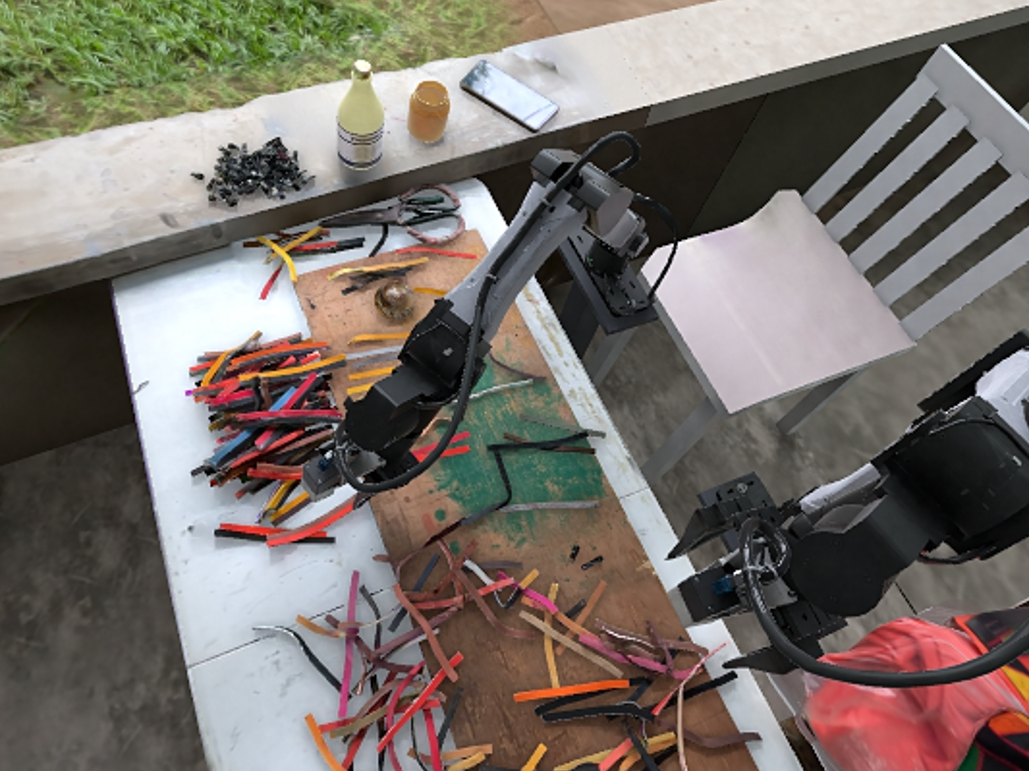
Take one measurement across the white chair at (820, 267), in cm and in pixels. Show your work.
Physical size ~ 40.5 cm
Edge pixels: (772, 197), (884, 359)
Size in the image = sqrt((884 - 772)**2 + (359 - 197)**2) = 197 px
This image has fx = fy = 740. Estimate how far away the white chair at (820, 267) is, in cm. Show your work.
Distance = focal length * physical size / size in the image = 740 * 40.5 / 197 = 152.1 cm
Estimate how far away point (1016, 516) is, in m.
0.478
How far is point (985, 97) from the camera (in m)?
1.264
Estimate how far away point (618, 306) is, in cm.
117.8
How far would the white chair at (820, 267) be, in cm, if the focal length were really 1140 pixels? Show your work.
Distance = focal length * physical size / size in the image = 1140 * 40.5 / 197 = 234.4 cm
